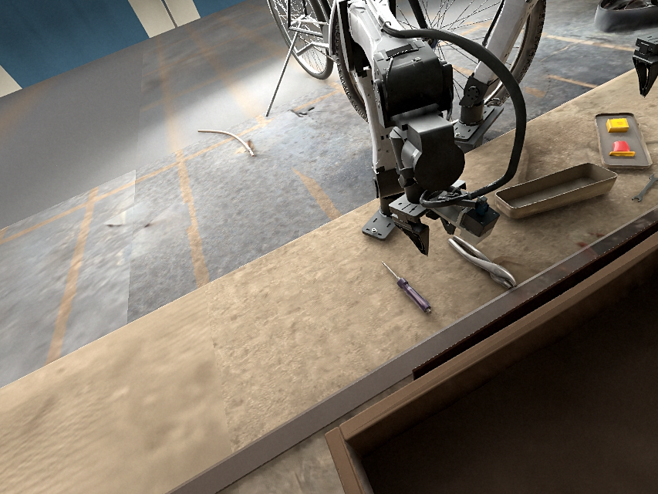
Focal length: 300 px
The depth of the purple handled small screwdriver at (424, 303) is 58.3 cm.
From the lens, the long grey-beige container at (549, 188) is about 71.5 cm away.
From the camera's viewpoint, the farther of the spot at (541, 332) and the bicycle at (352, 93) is the bicycle at (352, 93).
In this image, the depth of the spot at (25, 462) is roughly 58.2 cm.
